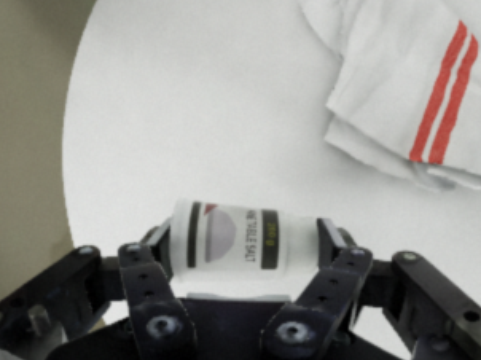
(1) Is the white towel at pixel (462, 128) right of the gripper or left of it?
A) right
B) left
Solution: A)
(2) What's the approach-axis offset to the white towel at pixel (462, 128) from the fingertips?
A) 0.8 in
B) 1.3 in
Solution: A)
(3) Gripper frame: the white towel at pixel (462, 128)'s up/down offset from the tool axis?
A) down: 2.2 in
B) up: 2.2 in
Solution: B)
